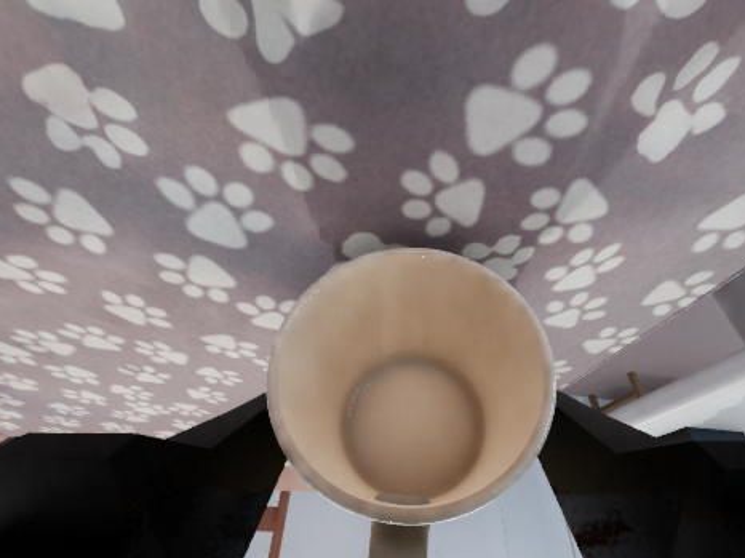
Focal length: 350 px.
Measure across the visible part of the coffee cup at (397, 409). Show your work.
Physical size ≈ 7.7 cm
Endpoints: (300, 476), (535, 315)
Size in the image = √((535 − 300)² + (476 − 315)²) = 285 px
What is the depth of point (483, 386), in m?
0.15
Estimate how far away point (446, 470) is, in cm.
14.7
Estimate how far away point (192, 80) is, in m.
0.10
